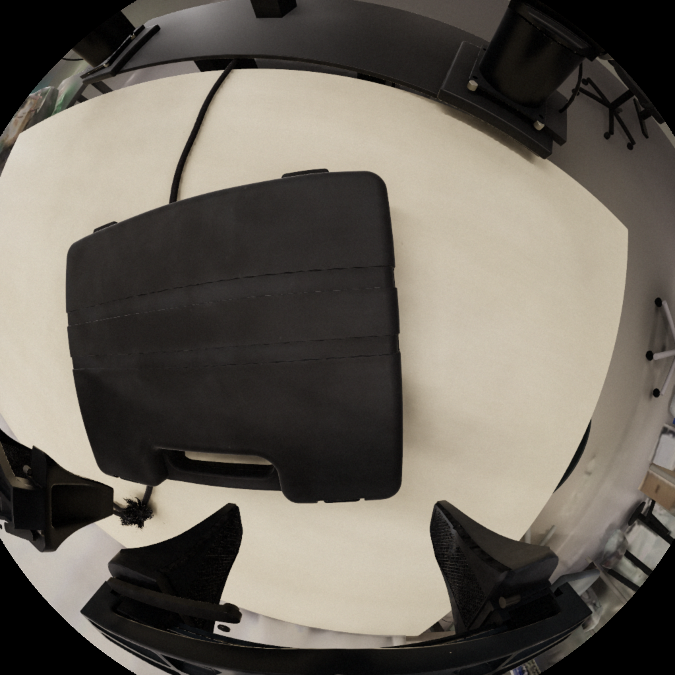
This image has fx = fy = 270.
<question>How far left or right of the fingertips is point (93, 263)?</question>
<answer>Left by 186 millimeters.</answer>
<question>Is the black cord near (174, 194) left or right of the gripper, and by how much?</question>
<answer>Left by 151 millimeters.</answer>
<question>Must the end effector translate rightward to align with the black case near (235, 286)? (Y/N)</question>
<answer>N.</answer>
<question>How much left-right adjustment before the fingers are lined up with point (368, 116)?</question>
<answer>Right by 29 millimeters.</answer>
<question>Gripper needs to go left or right to reach point (589, 379)?</question>
<answer>Right.</answer>
<question>Is the black case near (235, 286) higher or lower than the gripper's aim point in the wrist camera, and by what distance?</question>
<answer>Up by 122 millimeters.</answer>
<question>Hand frame: point (368, 116)'s up/down offset from the tool axis?</question>
<answer>Up by 294 millimeters.</answer>
<question>What up/down adjustment of the end effector, in its own frame, centers it on the black cord near (174, 194)?</question>
<answer>Up by 223 millimeters.</answer>
